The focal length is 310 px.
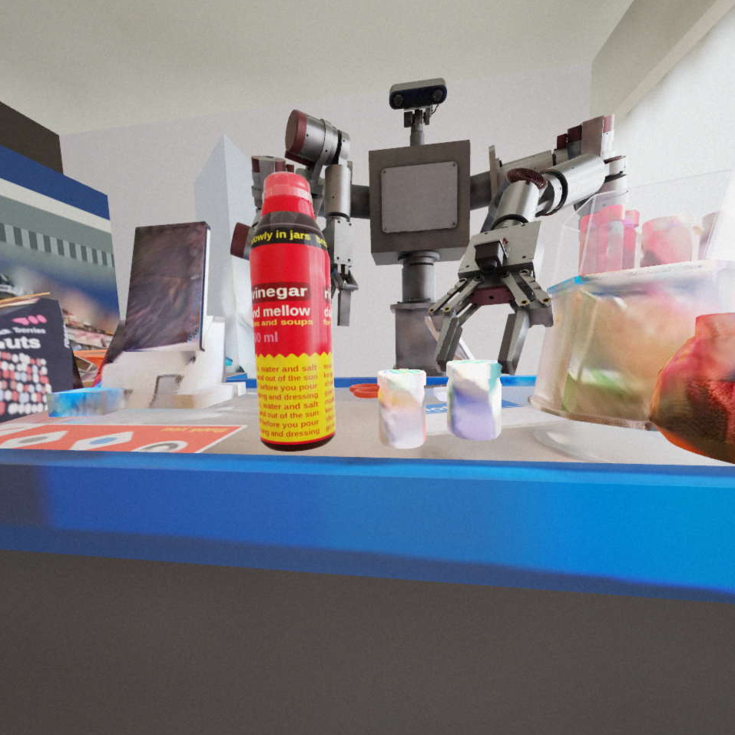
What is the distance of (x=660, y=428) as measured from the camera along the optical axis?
12.63 inches

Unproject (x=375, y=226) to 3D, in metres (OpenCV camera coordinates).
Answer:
(0.020, -0.400, 0.897)

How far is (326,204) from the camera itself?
1.999 ft

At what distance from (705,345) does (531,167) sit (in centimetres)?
74.0

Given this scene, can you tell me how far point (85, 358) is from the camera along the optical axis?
3.013 ft

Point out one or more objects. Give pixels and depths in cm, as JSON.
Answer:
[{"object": "chewing gum tub", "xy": [468, 397], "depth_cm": 29.2}, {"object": "till", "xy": [167, 262], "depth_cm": 58.7}, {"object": "red vinegar bottle", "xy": [302, 392], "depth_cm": 31.3}, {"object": "small blue box", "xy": [108, 398], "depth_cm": 50.6}]

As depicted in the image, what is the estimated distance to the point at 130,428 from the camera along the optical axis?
0.41 m

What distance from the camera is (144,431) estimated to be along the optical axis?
1.316ft

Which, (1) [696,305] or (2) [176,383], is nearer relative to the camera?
(1) [696,305]

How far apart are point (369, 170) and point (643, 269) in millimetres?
744

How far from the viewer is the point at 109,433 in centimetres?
39.4

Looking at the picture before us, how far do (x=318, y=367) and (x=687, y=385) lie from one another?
342 millimetres

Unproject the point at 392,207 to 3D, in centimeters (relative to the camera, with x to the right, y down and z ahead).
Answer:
(6.6, -44.5, 88.3)

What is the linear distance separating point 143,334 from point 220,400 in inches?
7.00

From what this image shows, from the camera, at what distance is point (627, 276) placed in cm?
37.9

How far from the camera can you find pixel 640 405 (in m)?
0.38

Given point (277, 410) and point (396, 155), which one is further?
point (396, 155)

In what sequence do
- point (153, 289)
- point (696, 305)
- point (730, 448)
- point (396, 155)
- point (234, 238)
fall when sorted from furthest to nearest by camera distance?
1. point (396, 155)
2. point (234, 238)
3. point (153, 289)
4. point (696, 305)
5. point (730, 448)
